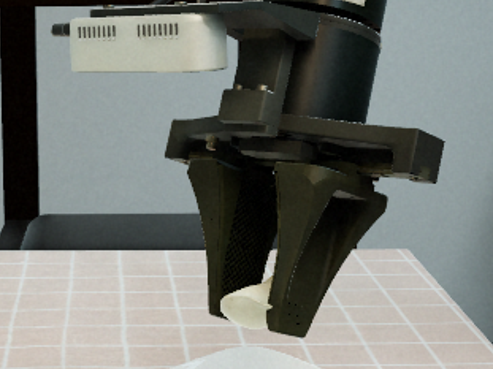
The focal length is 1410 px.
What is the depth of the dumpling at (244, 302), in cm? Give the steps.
Actual size ≈ 2.1 cm
Edge pixels: (220, 302), (267, 302)
Size in the image = 267 - 220 = 47 px
Distance = focal length · actual size / size in the image = 1410 · 2.1 / 47 = 63.0 cm
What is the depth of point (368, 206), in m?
0.61
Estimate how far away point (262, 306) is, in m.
0.61
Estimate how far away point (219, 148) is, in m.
0.67
